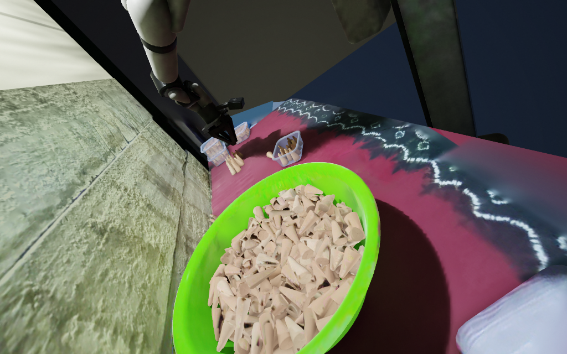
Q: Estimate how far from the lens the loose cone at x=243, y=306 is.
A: 283 millimetres.
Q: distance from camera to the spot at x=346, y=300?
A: 195 millimetres.
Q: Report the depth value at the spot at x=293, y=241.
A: 324 millimetres.
